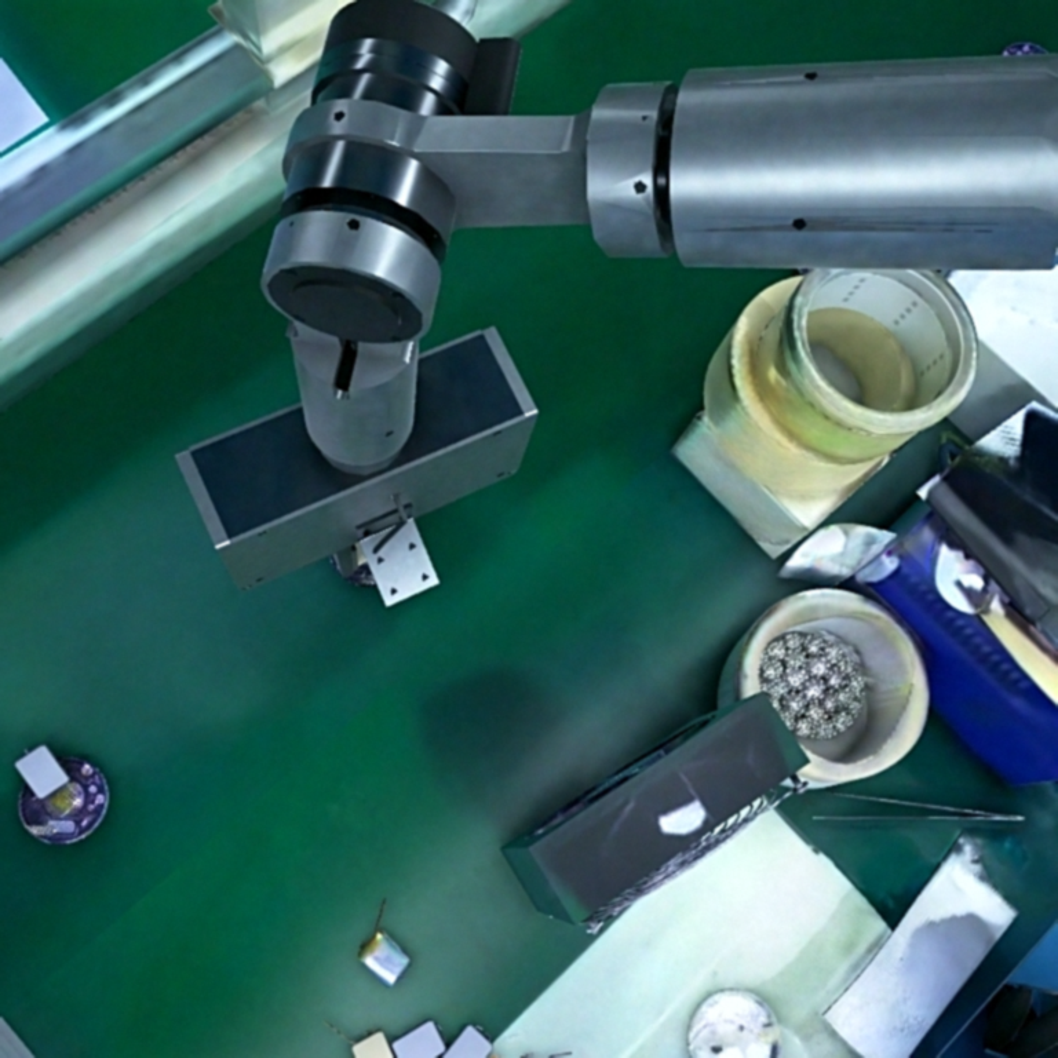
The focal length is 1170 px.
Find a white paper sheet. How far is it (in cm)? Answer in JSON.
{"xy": [959, 885], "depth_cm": 64.5}
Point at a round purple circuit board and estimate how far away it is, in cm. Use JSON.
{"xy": [62, 787], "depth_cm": 59.7}
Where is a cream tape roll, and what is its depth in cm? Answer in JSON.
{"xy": [916, 420], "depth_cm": 54.4}
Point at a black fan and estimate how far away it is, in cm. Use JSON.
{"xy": [703, 770], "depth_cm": 51.9}
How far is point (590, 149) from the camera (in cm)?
31.2
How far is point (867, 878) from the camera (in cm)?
64.2
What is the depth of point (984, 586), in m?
0.595
